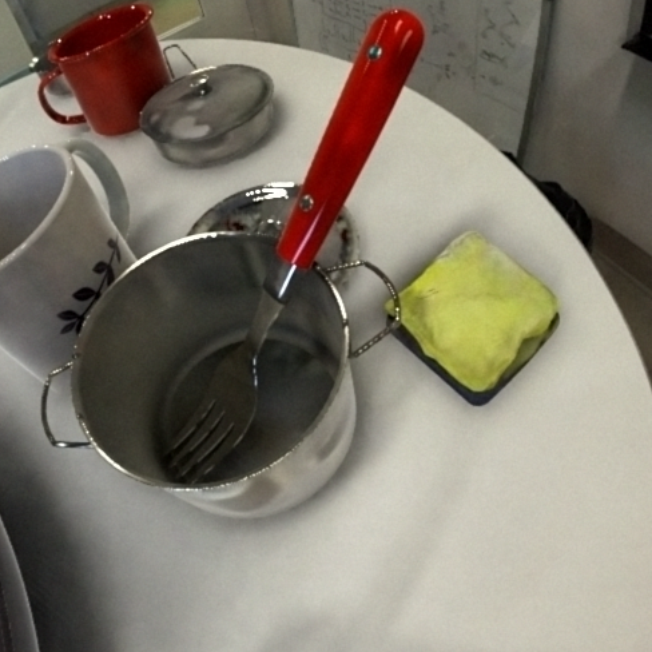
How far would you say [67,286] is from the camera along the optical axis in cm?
16.5

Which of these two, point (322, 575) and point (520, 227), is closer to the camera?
point (322, 575)

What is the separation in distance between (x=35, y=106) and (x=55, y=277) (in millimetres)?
380

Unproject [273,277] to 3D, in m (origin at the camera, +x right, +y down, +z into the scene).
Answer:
(-0.017, -0.016, 0.156)

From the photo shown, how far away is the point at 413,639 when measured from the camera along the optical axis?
15.1cm

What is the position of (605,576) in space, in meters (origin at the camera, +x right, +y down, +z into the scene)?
(0.110, 0.100, 0.150)

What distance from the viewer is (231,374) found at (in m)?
0.181

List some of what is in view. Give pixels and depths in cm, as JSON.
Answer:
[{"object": "yellow-green sponge", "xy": [485, 302], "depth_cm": 19.8}, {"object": "white mug", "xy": [22, 287], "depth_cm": 14.9}, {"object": "red mug", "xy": [120, 59], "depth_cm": 28.1}, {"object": "round metal cookware", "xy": [169, 119], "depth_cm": 28.0}, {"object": "red-handled utensil", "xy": [322, 185], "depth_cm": 13.9}]

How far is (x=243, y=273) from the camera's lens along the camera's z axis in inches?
7.47

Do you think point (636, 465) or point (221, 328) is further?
point (221, 328)

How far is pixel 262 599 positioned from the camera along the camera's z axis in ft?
0.542

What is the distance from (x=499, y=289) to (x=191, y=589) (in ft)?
0.586

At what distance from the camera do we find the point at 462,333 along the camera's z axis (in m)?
0.191

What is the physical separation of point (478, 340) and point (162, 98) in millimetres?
265

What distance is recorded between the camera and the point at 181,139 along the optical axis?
0.901 feet

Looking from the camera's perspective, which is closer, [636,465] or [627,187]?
[636,465]

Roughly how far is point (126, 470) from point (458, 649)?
0.133 meters

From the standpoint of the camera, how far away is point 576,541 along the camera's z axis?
16.0 centimetres
